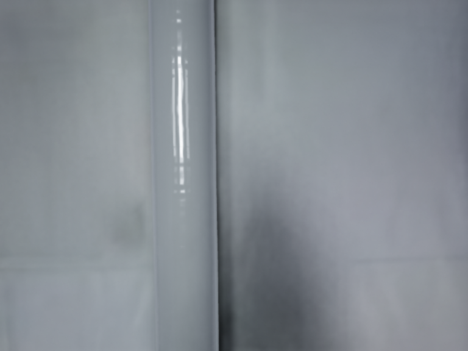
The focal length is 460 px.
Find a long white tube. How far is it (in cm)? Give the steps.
Pixel: (179, 303)
Edges: (151, 176), (216, 174)
Size in pixels = √((216 − 151)² + (176 − 174)²) = 65 px
Actual size ≈ 4.7 cm
Depth = focal length × actual size / size in pixels = 460 × 4.7 / 65 = 33.3 cm
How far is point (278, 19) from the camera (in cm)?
35.8
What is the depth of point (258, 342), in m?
0.372
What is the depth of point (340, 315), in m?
0.369
